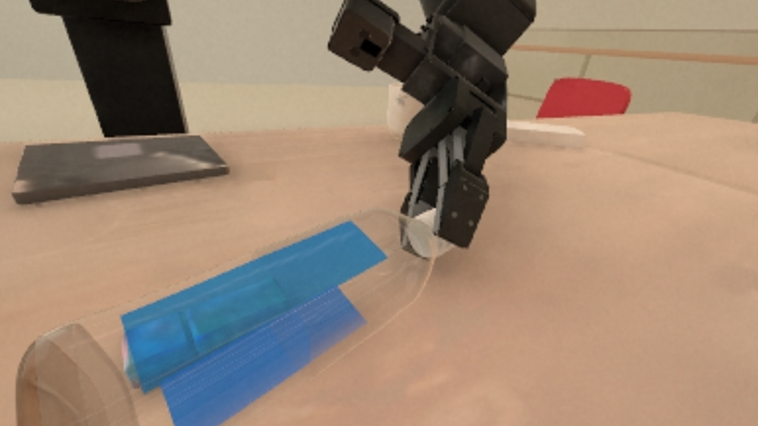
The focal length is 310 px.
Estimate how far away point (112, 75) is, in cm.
61.0
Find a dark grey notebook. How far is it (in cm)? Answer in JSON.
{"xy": [34, 181], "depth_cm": 30.6}
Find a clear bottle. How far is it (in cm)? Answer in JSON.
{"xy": [120, 417], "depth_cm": 9.1}
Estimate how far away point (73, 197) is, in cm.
30.8
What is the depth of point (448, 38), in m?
0.298
